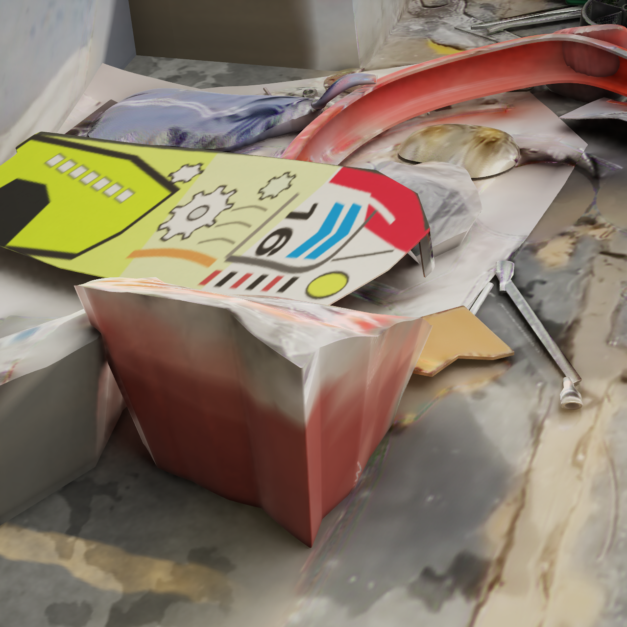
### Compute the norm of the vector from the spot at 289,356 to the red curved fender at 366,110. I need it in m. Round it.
0.7 metres.

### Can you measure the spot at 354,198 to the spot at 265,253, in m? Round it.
0.1 metres.

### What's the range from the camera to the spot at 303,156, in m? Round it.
1.7 metres.

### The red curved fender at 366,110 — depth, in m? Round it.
1.7 metres.

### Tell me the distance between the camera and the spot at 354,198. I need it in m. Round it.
1.5 metres.

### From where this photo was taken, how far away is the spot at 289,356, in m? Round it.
1.1 metres.

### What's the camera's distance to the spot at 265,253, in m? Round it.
1.5 metres.

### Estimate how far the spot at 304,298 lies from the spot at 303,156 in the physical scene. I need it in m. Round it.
0.3 metres.

